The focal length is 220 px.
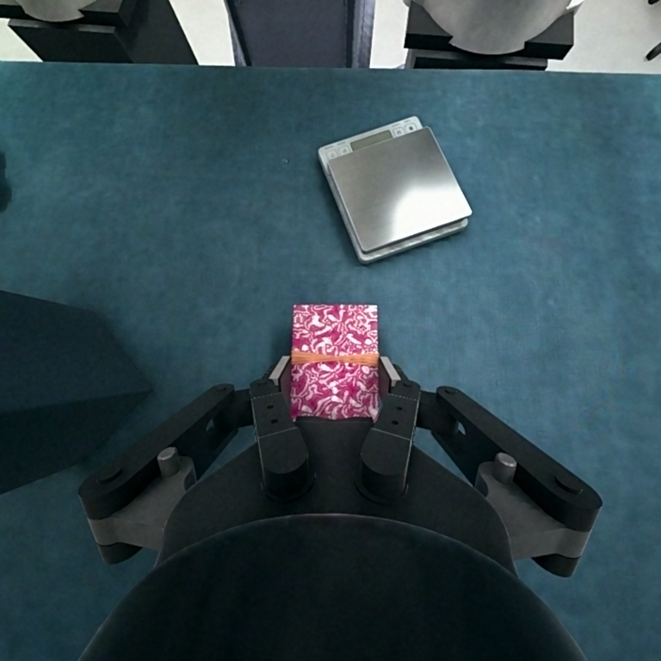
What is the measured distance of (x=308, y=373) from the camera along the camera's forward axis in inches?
5.80

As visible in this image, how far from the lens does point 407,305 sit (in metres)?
0.199

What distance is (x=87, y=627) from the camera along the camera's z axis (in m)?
0.170

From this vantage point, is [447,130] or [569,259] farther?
[447,130]

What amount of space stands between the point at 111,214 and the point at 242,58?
39.7 centimetres

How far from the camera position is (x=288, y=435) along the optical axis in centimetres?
6.6

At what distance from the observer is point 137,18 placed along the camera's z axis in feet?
0.932

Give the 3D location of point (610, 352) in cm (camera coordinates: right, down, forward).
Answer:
(24.1, 1.9, 18.7)

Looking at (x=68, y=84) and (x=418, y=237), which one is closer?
(x=418, y=237)

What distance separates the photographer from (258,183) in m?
0.223

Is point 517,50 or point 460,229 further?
point 517,50

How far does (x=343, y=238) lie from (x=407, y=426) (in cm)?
18.4

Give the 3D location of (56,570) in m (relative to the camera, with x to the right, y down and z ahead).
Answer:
(-0.222, 0.194, 0.177)

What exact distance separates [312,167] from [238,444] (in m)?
0.274

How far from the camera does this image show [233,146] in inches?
9.06

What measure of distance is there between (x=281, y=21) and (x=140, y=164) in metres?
0.330

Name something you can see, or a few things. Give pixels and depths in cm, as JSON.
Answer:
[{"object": "digital scale", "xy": [365, 170], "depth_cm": 19.9}]

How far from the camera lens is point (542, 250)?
0.203 m
